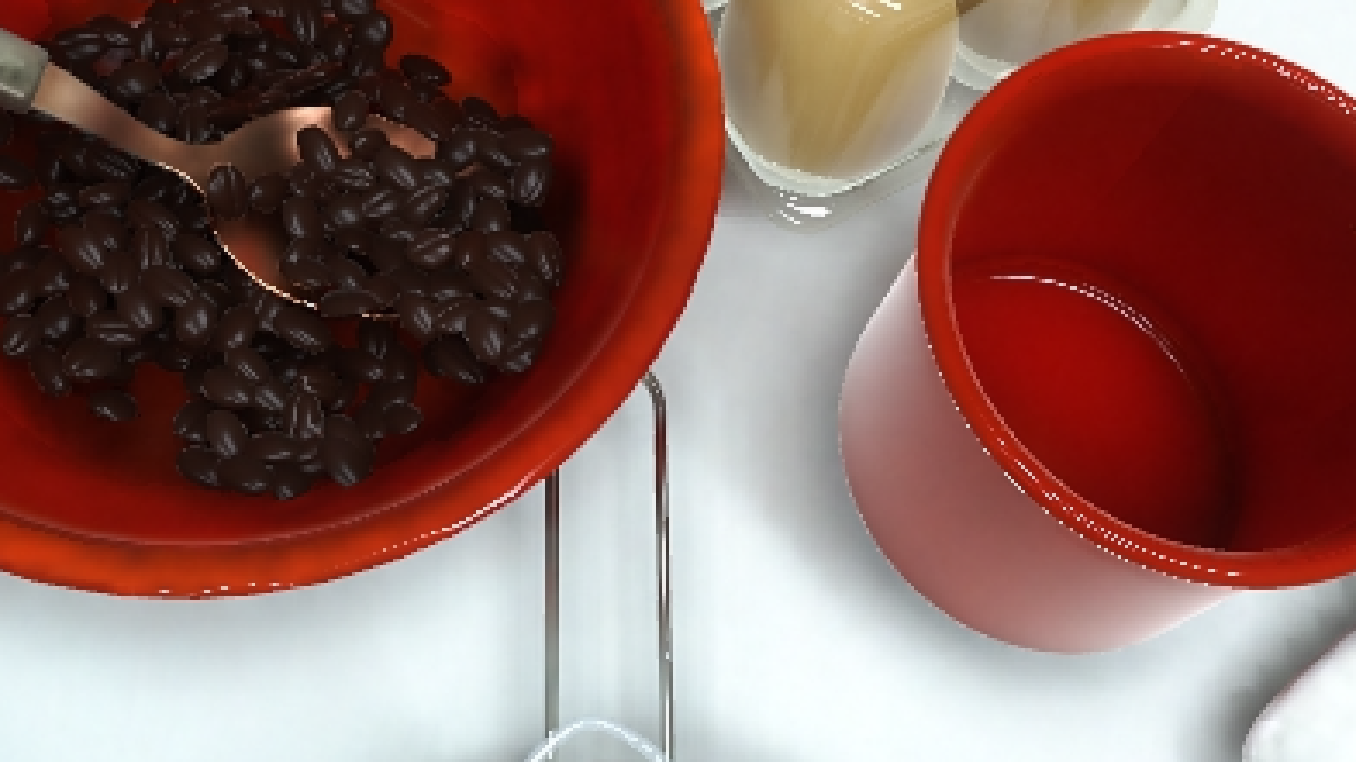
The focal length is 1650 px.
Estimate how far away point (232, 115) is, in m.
0.304
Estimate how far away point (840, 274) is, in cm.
33.1
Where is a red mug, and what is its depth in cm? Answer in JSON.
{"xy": [1092, 477], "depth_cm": 31.8}
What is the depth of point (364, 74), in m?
0.324
